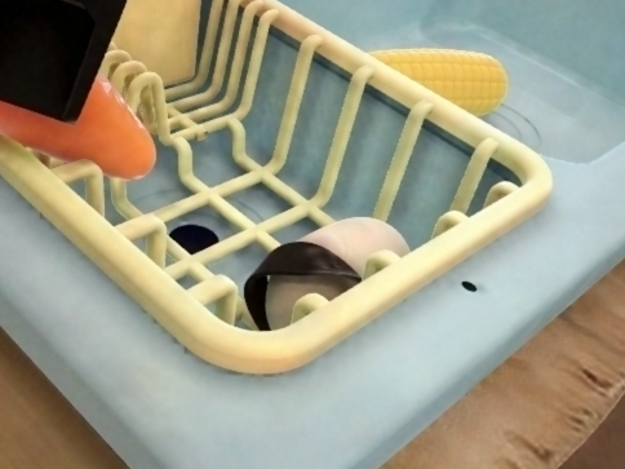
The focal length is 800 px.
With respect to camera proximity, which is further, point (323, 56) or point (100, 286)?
point (323, 56)

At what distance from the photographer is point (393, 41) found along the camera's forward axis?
1.451ft

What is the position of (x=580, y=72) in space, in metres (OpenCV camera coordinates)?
(0.150, -0.091, 0.448)

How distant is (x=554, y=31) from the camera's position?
451 mm

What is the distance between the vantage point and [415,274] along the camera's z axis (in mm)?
186

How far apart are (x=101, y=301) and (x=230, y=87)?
0.15m

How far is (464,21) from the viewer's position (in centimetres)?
47.9

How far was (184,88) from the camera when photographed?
310mm

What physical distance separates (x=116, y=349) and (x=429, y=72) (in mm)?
232

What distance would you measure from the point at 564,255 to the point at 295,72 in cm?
11.7

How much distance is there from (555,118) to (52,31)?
30.7 cm

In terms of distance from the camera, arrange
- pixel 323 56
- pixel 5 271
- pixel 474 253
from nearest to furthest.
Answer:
pixel 5 271 < pixel 474 253 < pixel 323 56

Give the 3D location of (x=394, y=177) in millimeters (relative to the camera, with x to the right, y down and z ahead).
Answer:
(27, -19, 266)

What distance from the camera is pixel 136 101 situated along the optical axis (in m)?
0.26

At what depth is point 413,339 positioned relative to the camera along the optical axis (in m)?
0.18

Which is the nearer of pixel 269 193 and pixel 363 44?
pixel 269 193

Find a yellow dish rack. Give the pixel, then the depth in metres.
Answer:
(169, 43), 0.303 metres

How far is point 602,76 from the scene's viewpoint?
0.44m
